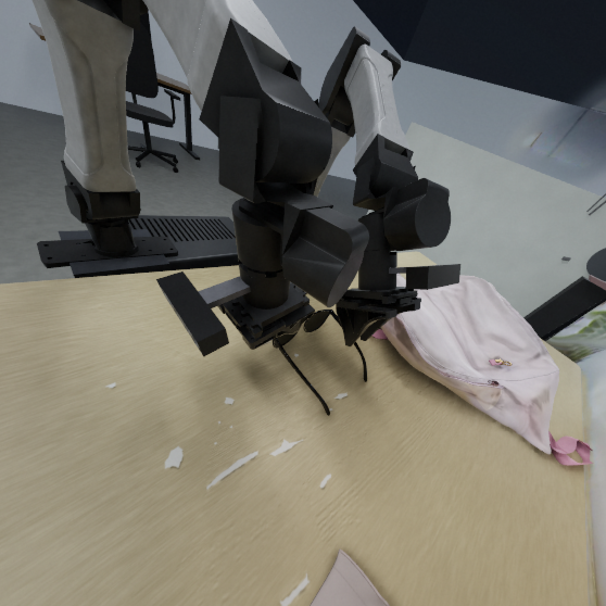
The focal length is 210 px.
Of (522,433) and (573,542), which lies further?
(522,433)

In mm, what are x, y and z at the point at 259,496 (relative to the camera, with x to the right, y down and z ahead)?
(-46, 217, 226)

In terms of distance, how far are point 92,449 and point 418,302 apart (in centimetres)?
42.9

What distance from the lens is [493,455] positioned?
13.29 inches

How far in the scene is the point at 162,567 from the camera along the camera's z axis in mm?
177

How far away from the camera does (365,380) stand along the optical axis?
0.378 meters

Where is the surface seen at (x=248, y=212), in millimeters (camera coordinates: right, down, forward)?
(-43, -73, 187)

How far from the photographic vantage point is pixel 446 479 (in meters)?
0.288

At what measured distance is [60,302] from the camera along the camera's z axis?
33.8cm

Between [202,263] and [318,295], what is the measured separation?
600 millimetres

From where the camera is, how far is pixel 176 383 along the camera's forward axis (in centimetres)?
29.4

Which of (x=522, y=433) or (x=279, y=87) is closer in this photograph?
(x=279, y=87)

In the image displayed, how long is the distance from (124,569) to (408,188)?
17.80 inches

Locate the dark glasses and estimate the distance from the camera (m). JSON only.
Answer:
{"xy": [285, 339], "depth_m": 0.386}

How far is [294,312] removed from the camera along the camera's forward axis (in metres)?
0.288

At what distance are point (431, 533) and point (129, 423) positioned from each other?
0.389 metres

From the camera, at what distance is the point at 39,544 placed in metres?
0.174

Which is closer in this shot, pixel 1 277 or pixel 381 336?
pixel 381 336

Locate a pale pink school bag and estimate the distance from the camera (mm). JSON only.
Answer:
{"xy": [497, 379], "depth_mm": 417}
